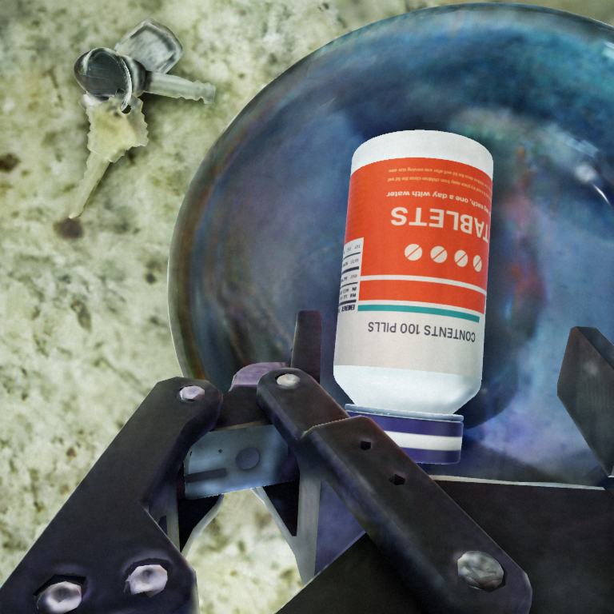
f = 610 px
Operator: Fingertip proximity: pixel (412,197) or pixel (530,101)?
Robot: Pixel (412,197).
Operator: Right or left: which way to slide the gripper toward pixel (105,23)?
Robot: Left.
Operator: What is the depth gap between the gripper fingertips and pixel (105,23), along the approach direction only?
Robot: 137 millimetres.
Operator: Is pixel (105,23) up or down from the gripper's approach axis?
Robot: Up.
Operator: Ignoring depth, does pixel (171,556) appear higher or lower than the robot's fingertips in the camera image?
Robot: Lower.
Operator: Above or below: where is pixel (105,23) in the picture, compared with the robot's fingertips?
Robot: Above.
